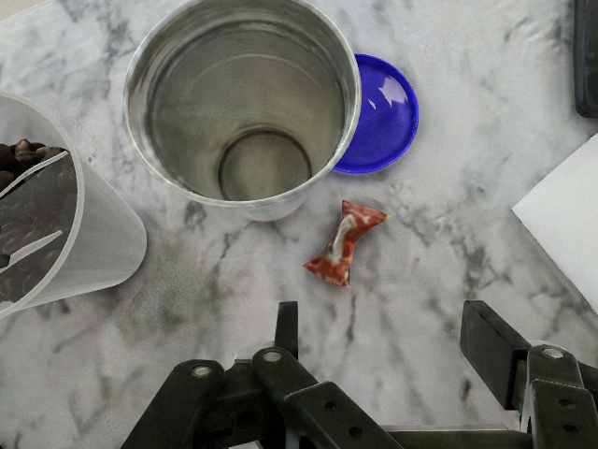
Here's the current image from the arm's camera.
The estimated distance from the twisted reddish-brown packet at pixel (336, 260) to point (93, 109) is 20.3 centimetres.
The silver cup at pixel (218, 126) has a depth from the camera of 26.7 centimetres.
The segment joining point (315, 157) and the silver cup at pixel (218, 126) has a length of 6.5 centimetres.
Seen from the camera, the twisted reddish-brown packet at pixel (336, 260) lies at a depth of 26.7 centimetres.
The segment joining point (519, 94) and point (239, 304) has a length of 24.9 centimetres.
